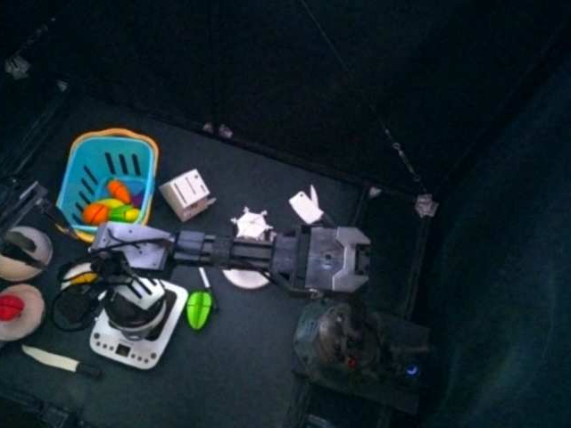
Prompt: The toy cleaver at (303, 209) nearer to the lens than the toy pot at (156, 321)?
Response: no

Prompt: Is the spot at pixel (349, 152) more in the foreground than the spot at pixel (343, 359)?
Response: no

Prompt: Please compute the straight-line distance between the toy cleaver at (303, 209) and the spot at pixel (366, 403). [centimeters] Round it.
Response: 47

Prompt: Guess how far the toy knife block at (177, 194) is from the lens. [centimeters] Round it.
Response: 99

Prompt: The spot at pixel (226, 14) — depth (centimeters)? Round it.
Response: 89

